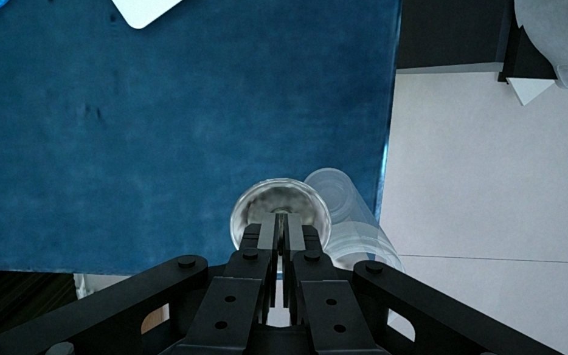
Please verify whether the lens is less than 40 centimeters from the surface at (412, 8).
no
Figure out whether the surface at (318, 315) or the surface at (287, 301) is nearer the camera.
That would be the surface at (318, 315).
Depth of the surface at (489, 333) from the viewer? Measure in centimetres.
It's about 8.1 centimeters away.
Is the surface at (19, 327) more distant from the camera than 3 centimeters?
yes
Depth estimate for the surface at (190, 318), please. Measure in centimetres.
Depth: 10.5 centimeters.
